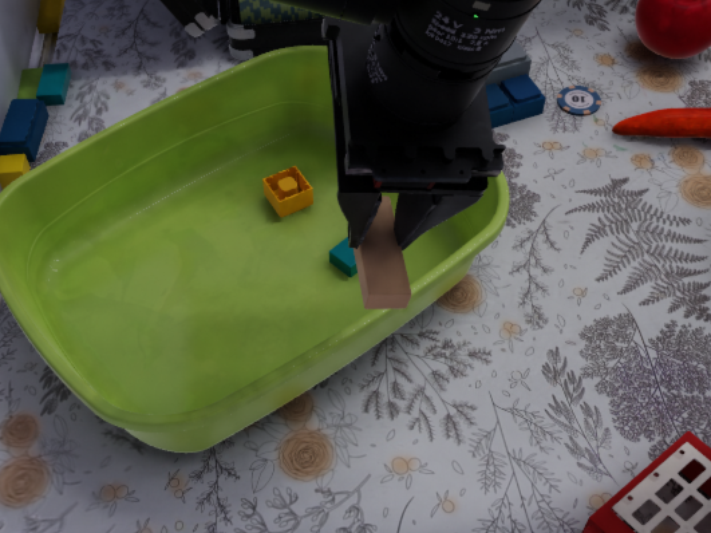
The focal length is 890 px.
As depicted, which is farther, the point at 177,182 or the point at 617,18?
the point at 617,18

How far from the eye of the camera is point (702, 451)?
0.589 metres

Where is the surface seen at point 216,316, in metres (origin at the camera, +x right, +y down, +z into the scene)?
(-0.109, 0.039, 0.693)

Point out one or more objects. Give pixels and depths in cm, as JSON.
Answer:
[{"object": "blue toy block", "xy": [14, 130], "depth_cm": 80.2}, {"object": "tan block", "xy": [382, 261], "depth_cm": 51.9}, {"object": "red tomato", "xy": [666, 14], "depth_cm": 83.9}]

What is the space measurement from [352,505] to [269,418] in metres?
0.089

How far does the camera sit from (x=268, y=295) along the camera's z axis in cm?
70.6

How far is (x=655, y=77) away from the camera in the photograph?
0.873m

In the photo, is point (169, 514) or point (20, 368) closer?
point (169, 514)

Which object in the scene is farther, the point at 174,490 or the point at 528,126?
the point at 528,126

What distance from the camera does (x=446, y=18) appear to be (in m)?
0.368

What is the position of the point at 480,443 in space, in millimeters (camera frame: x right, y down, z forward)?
(87, 124, 629)

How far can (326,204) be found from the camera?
76.8 centimetres

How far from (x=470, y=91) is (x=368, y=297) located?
0.450 ft

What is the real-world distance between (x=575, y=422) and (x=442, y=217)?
8.93 inches

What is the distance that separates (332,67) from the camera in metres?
0.478

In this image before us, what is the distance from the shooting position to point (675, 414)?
2.112 ft

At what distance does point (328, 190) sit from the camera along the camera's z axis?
0.779 metres

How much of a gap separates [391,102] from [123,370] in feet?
1.113
